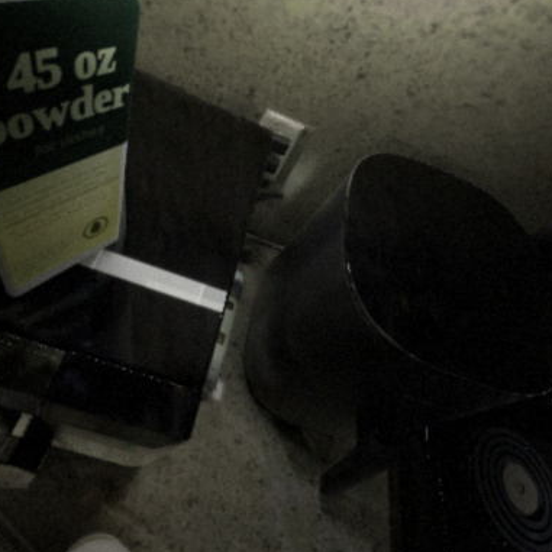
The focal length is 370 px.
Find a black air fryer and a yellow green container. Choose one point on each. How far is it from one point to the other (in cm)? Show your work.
Black air fryer: at (365, 354), depth ~ 33.4 cm
Yellow green container: at (36, 157), depth ~ 16.3 cm
Gap in the image plane ~ 24.4 cm
Depth gap = 33.4 - 16.3 = 17.1 cm
Straight-line distance = sqrt(gap in the image plane**2 + depth gap**2) = sqrt(24.4**2 + 17.1**2) = 29.8 cm
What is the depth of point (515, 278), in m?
0.401
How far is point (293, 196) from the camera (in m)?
0.590
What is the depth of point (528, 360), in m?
0.346
